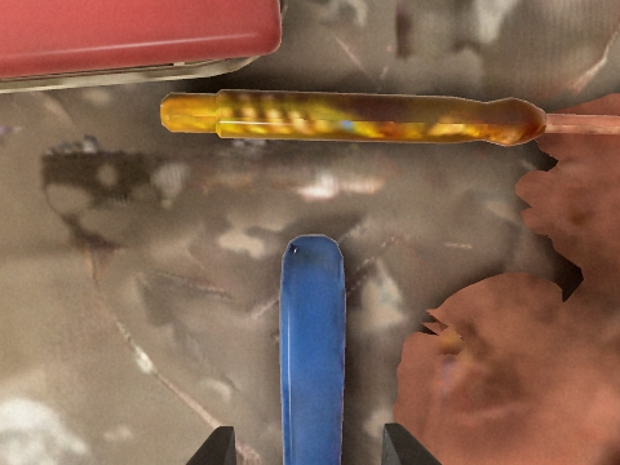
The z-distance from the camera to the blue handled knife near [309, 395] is 15 centimetres.
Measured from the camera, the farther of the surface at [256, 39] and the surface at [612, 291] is the surface at [612, 291].
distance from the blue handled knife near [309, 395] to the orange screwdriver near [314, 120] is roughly 7 centimetres
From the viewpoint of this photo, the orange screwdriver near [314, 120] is 14 centimetres away.
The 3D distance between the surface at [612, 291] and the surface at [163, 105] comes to 11 centimetres.
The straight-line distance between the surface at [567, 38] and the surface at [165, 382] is 13 centimetres.
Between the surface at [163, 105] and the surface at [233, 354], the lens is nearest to the surface at [163, 105].
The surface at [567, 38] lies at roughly 15 centimetres from the camera.
